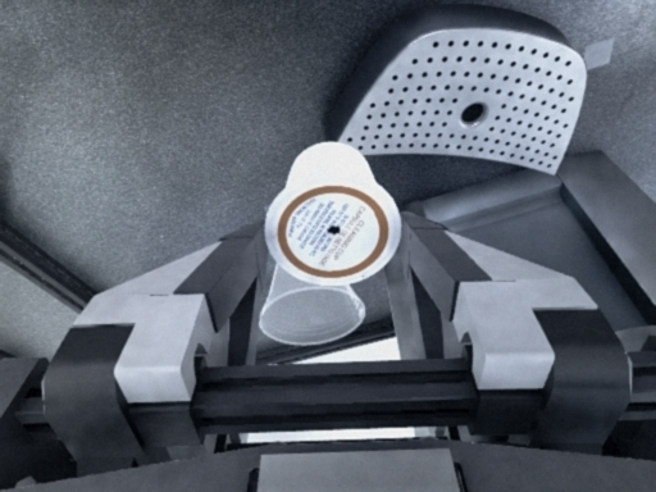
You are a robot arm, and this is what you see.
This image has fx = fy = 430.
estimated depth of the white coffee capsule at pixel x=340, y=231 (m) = 0.166
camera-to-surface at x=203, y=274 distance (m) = 0.103
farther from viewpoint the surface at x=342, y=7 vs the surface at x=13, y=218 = surface at x=13, y=218
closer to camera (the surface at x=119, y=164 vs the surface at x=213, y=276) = surface at x=213, y=276
